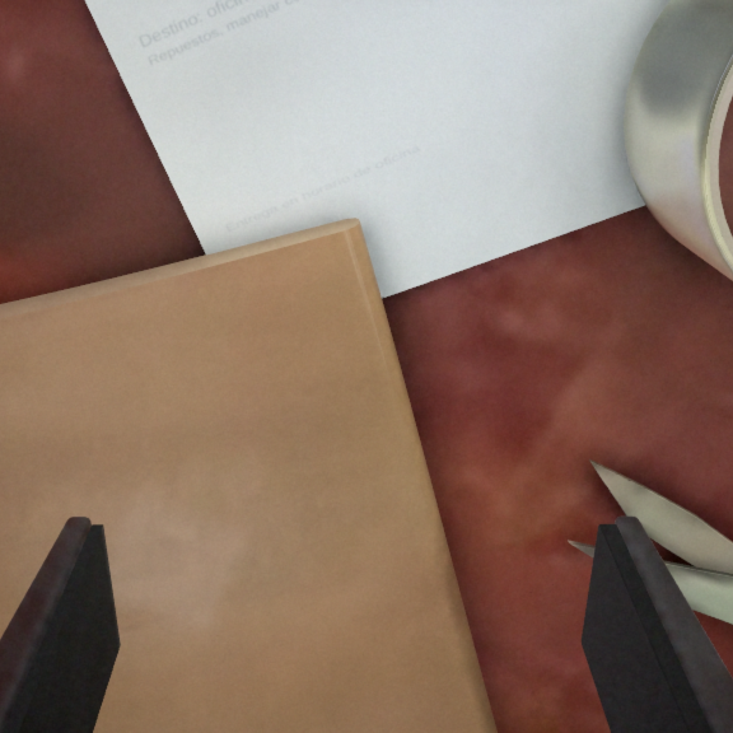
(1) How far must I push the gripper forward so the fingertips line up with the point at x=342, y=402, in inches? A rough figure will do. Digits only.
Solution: 3
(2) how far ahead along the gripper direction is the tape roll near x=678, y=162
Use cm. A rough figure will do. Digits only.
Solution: 6
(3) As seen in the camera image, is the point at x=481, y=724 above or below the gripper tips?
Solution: Below.
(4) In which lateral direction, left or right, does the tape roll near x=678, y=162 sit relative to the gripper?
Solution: right
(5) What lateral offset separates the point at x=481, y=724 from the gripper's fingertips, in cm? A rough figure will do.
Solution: 4 right
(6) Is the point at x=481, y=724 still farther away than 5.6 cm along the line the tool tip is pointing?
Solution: Yes.
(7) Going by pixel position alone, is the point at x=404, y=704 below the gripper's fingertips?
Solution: Yes.
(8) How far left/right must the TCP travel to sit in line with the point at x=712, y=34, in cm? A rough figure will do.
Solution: 7 right
